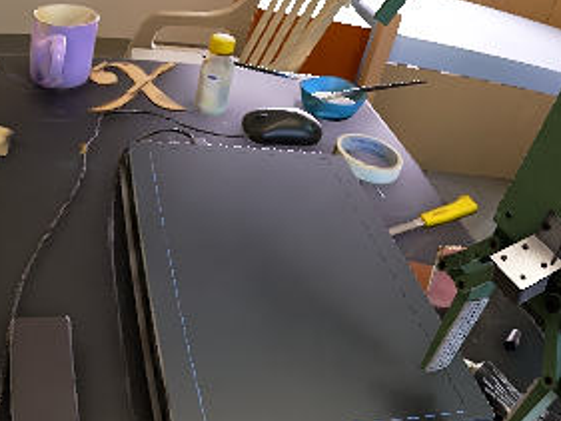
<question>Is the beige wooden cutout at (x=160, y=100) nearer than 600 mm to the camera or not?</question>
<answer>No</answer>
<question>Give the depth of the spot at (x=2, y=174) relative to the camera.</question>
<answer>637 mm</answer>
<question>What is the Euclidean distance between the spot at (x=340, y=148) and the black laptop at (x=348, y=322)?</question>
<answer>342 mm</answer>
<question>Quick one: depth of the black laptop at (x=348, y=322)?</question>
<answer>500 mm</answer>
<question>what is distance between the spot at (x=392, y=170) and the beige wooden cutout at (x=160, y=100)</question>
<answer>313 mm</answer>
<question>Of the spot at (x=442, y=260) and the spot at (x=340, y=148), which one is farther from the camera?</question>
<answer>The spot at (x=340, y=148)</answer>
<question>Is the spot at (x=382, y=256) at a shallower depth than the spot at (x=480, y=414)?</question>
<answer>No</answer>
